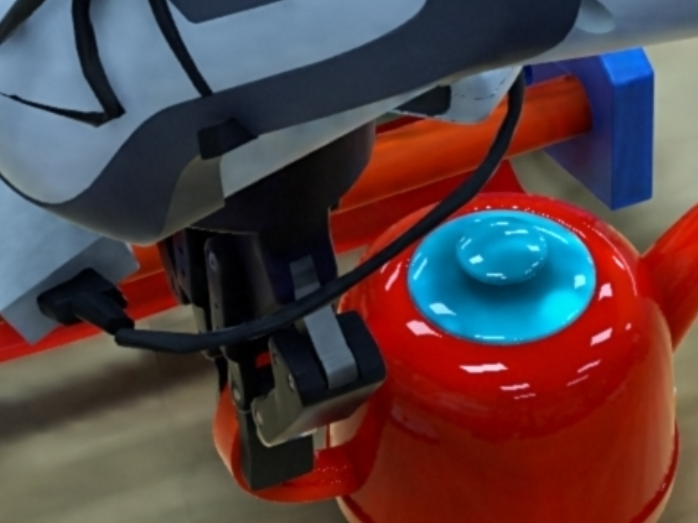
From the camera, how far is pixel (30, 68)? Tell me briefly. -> Depth: 1.2m.
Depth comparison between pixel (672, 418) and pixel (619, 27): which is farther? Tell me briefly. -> Pixel (672, 418) is deeper.
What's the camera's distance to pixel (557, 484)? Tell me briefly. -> I'd estimate 1.5m.
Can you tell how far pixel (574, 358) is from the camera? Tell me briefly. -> It's 1.5m away.
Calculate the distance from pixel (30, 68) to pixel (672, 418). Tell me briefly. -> Roughly 0.4m in a straight line.
